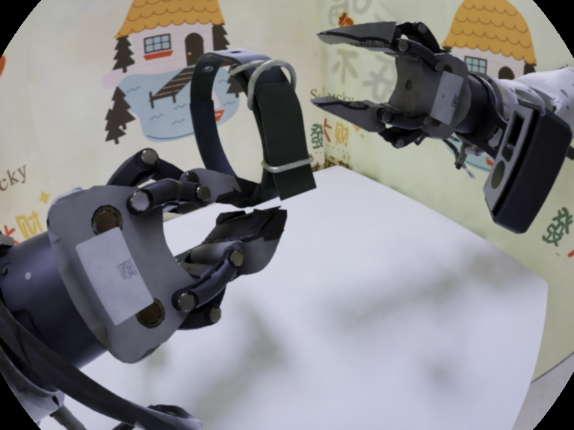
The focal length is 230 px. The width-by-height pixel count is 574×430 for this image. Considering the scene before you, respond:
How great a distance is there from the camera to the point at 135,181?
0.270ft

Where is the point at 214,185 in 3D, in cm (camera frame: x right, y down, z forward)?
(-3.9, -1.6, 11.5)

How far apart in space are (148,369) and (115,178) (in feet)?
0.725

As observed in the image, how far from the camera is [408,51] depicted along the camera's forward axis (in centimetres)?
10.0

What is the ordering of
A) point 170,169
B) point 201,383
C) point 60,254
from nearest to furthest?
point 60,254 → point 170,169 → point 201,383

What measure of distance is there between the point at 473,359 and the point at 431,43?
0.309m

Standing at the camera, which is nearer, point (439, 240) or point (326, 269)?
point (326, 269)

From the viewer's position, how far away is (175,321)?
0.080 metres

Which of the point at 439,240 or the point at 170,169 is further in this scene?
the point at 439,240

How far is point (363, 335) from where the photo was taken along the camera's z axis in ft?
0.691

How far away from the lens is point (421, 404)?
0.132 metres

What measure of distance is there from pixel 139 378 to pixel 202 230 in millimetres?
267

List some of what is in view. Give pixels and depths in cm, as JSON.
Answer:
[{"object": "coiled black dog collar", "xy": [286, 150], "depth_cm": 9.5}]

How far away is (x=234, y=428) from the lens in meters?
0.132

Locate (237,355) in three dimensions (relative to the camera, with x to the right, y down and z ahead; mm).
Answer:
(-51, 145, 197)

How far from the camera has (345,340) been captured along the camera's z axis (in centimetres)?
20.9

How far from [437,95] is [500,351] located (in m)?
0.295

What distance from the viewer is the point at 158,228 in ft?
0.268
